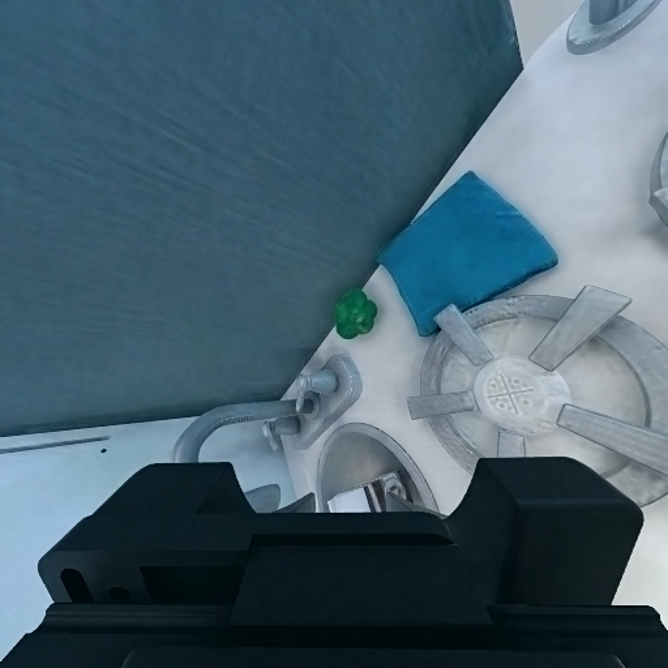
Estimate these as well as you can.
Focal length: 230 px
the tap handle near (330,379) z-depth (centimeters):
25.0
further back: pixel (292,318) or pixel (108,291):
pixel (292,318)
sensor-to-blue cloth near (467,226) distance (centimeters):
18.0
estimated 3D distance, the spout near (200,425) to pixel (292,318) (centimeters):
13.5
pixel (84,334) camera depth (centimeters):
18.0
